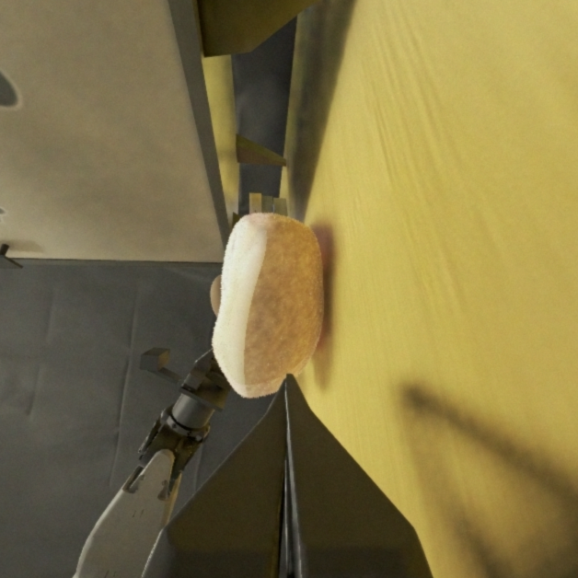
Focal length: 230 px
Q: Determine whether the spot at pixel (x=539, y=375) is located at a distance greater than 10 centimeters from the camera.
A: nope
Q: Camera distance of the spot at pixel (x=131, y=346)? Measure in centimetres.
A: 110.1
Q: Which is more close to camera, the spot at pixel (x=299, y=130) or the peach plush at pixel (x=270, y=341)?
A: peach plush at pixel (x=270, y=341)
